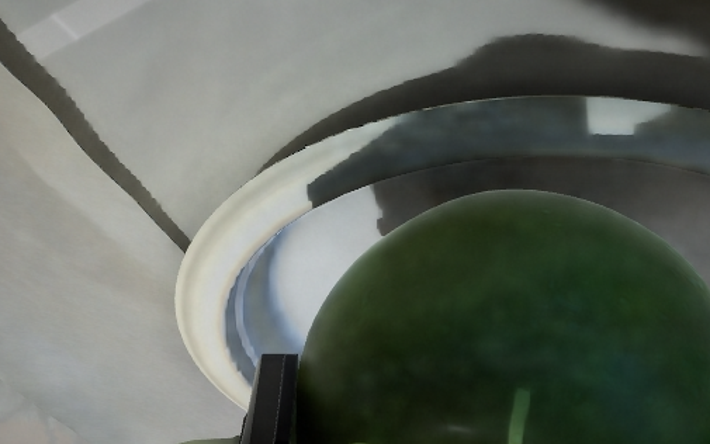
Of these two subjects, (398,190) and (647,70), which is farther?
(398,190)

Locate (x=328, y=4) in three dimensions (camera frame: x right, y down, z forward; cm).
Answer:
(-0.4, -3.4, 14.3)

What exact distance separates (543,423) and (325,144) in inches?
2.30

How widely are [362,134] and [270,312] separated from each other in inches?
3.07

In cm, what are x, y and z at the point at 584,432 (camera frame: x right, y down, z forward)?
(2.9, 2.7, 11.4)

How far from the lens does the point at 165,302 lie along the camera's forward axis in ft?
0.698

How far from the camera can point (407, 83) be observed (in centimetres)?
15.6

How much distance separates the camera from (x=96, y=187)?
6.96 inches

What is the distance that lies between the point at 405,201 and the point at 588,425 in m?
0.073

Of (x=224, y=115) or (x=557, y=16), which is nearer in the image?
(x=557, y=16)

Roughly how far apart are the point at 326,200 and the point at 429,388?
47mm

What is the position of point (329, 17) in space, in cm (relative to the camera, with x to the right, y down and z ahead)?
(-0.4, -3.3, 14.5)

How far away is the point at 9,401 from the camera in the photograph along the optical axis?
26.4cm

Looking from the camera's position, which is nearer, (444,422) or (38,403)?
(444,422)

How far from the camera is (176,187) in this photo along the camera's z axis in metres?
0.181

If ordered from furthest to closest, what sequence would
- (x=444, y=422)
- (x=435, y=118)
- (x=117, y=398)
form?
(x=117, y=398)
(x=435, y=118)
(x=444, y=422)

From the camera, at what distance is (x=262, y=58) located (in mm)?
152

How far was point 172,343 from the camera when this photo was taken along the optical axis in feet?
0.749

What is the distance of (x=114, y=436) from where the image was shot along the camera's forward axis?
0.905ft

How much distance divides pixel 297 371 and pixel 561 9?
0.072 metres

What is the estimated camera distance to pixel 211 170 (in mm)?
176

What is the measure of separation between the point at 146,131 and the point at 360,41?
46 millimetres

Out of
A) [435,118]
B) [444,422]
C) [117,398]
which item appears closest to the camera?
[444,422]
